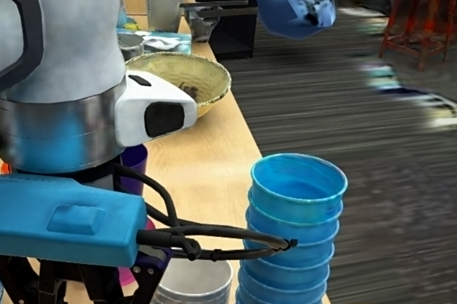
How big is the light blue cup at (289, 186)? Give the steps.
Actual span ≈ 7.0 cm
Edge pixels: (252, 179), (342, 197)
Apparent span = √((342 − 252)² + (197 − 179)²) = 92 px
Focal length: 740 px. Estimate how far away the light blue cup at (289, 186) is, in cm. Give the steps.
Depth = focal length × actual span / apparent span = 740 × 7.0 / 92 = 56.3 cm
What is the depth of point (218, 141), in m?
1.197
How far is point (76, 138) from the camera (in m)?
0.435
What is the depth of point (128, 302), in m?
0.530
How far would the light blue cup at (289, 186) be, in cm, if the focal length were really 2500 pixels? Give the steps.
Depth = focal length × actual span / apparent span = 2500 × 7.0 / 92 = 190.2 cm
